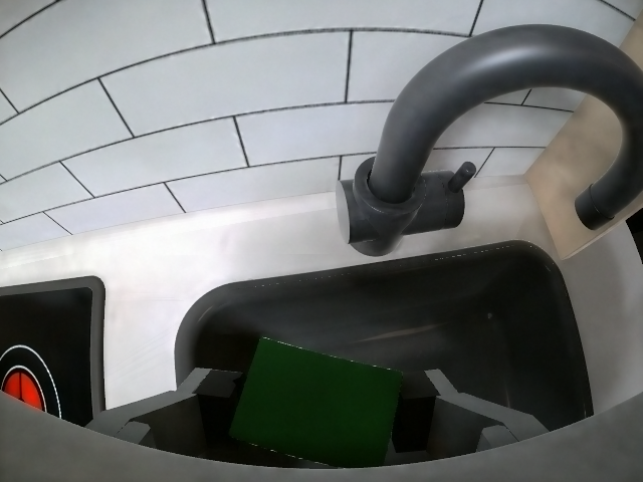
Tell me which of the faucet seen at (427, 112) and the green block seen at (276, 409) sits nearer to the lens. The green block.
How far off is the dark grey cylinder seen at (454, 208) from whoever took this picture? 14.8 cm.
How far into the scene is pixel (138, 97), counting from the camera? 10.4 cm.
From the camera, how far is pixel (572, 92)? 12.4 cm.
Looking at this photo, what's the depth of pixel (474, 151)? 17.1 cm.
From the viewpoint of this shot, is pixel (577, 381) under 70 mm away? No.
